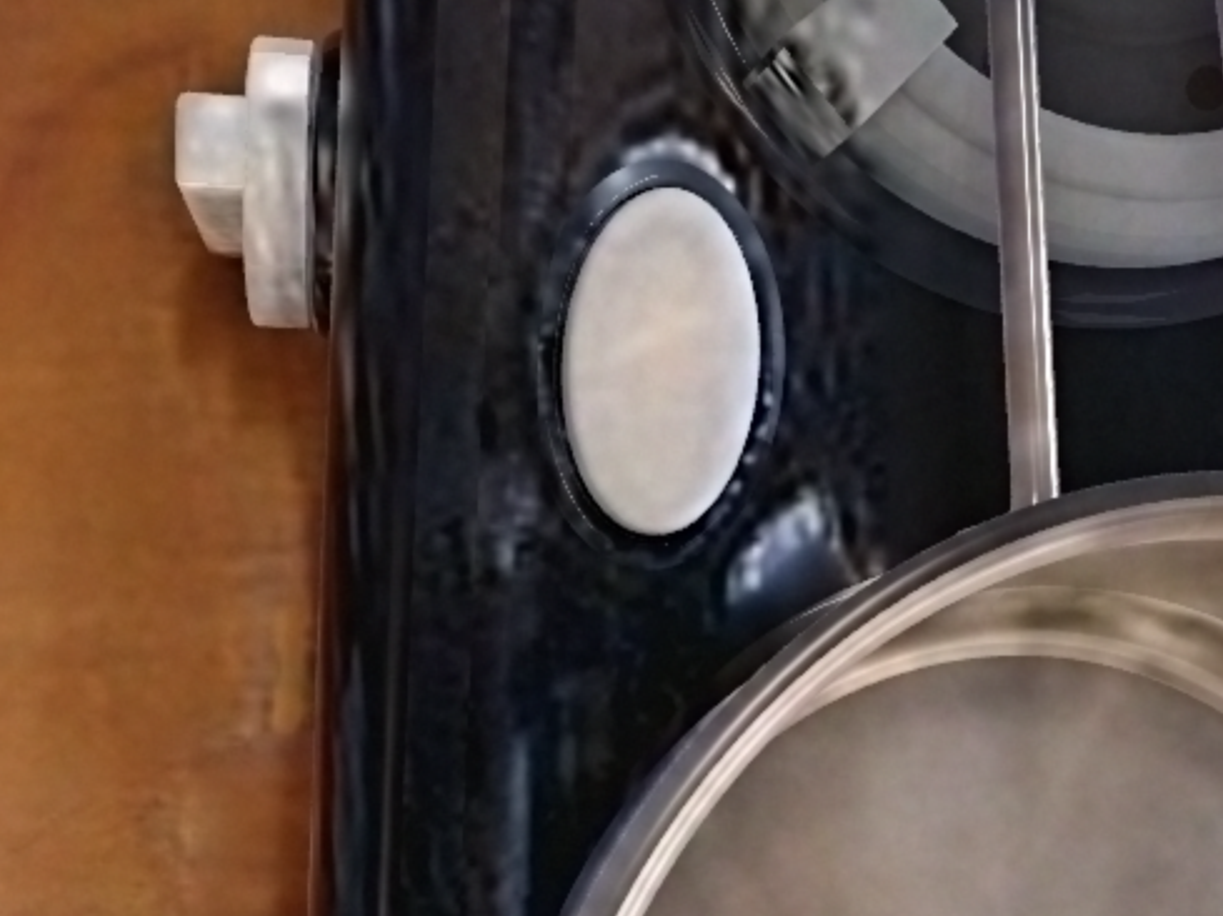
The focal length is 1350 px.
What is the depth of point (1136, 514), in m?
0.083
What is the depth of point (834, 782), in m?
0.108
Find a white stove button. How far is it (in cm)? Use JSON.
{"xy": [636, 431], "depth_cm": 11.6}
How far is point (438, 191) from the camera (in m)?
0.115
